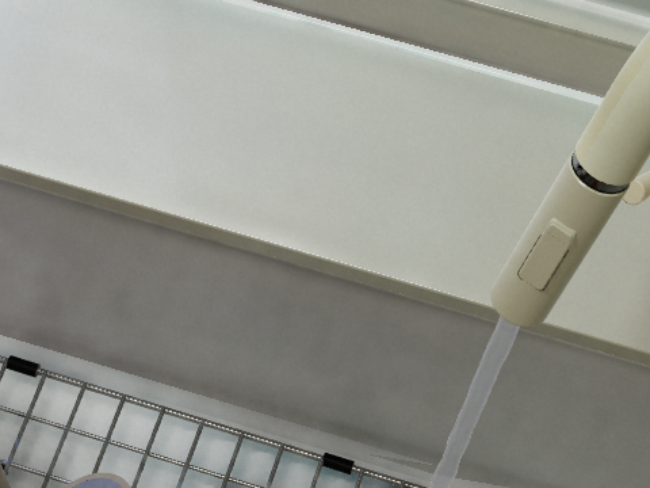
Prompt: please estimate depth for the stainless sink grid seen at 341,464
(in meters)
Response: 1.47 m

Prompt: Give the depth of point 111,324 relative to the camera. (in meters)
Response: 1.46 m

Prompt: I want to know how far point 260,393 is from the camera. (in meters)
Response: 1.48 m

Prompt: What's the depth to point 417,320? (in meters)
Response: 1.32 m

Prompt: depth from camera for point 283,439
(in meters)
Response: 1.50 m

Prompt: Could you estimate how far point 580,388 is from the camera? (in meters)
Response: 1.33 m

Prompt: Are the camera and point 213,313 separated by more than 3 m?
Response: No

